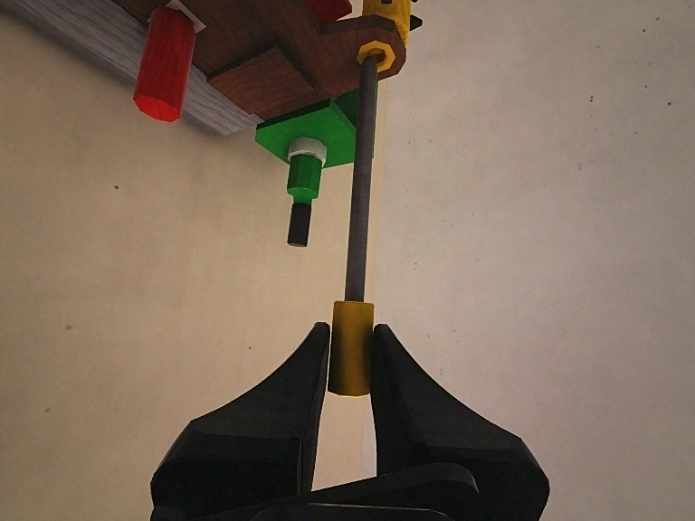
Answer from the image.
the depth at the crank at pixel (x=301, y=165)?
0.203 m.
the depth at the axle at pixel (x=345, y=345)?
0.111 m.
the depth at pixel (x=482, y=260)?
0.392 m.
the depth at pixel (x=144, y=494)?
0.175 m.
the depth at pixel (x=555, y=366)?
0.331 m.
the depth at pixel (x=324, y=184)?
0.345 m.
